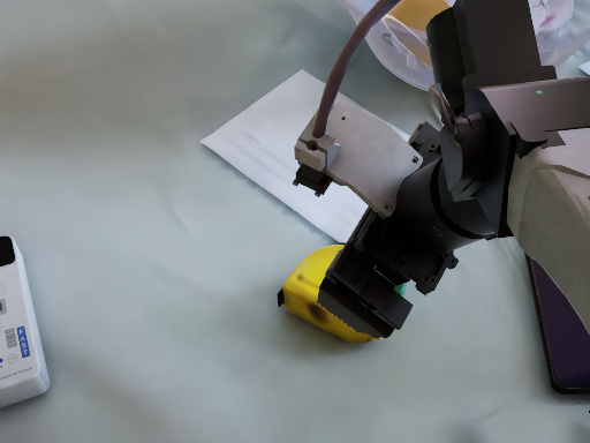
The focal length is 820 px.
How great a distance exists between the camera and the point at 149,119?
837 mm

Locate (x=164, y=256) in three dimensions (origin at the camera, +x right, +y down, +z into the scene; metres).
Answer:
(-0.116, 0.031, 0.730)

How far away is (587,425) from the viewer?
629 millimetres

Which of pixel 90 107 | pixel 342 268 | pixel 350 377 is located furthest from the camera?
pixel 90 107

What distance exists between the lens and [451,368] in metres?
0.658

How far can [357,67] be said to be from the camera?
2.875 ft

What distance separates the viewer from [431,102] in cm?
84.3

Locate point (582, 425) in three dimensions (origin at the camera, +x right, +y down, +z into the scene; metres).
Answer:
(0.221, 0.156, 0.629)

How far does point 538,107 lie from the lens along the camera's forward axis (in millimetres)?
367

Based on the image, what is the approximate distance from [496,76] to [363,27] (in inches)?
3.56

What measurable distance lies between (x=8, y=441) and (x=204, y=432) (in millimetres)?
150

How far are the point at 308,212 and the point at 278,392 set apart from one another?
179 mm

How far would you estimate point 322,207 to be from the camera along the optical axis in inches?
29.89

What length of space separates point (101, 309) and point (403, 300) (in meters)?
0.283

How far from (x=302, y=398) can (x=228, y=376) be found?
6.2 centimetres

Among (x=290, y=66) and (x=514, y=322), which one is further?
(x=290, y=66)

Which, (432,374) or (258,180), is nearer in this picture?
(432,374)

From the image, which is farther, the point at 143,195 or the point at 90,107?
the point at 90,107

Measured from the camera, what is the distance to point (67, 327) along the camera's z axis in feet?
2.256

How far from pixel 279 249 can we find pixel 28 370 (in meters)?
0.235

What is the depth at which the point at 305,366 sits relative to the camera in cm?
66.1

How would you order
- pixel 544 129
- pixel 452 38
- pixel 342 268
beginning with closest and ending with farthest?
pixel 544 129 < pixel 452 38 < pixel 342 268

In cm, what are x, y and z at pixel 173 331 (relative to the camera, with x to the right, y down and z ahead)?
(-10.2, 9.2, 68.5)
